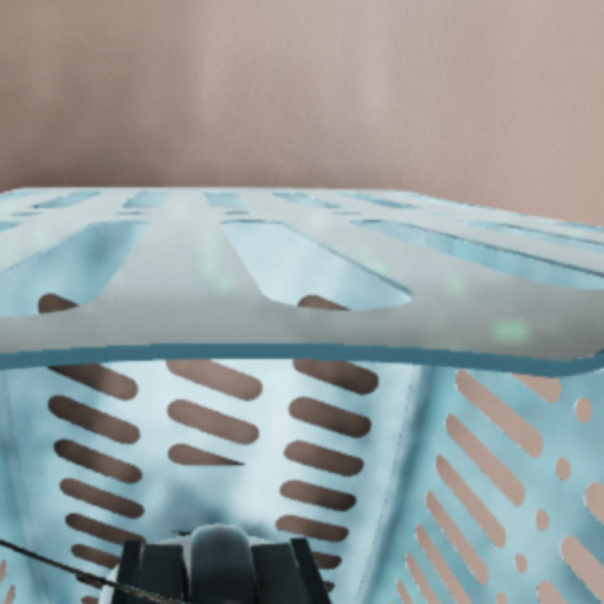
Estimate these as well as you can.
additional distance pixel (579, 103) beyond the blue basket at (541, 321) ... 14.2cm
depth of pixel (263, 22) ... 13.1cm
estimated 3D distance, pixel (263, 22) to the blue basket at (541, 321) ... 13.8cm
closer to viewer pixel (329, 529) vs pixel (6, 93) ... pixel (6, 93)
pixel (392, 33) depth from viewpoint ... 14.0cm
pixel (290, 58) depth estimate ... 13.6cm
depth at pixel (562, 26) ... 15.2cm
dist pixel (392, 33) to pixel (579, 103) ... 8.1cm
